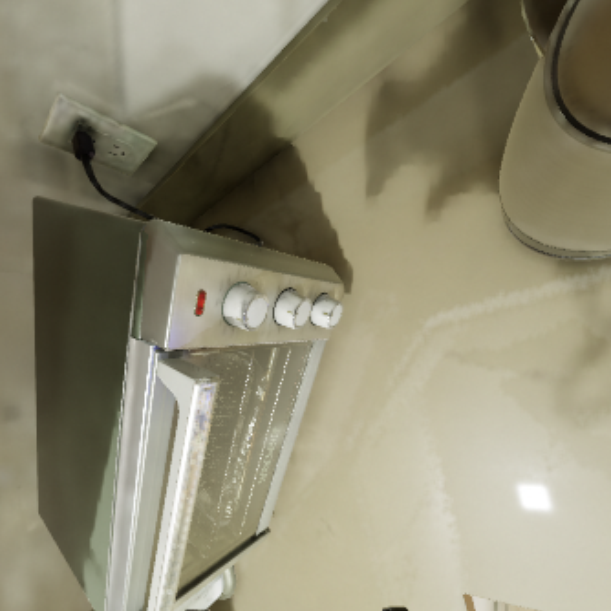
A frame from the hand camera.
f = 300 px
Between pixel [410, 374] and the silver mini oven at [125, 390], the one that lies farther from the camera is pixel [410, 374].
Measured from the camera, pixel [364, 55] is 413 mm away.
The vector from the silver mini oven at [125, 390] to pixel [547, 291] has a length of 404 mm.
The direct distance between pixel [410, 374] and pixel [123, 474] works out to 339 mm.
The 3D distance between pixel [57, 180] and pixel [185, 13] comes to 263 mm.
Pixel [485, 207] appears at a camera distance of 375 mm.
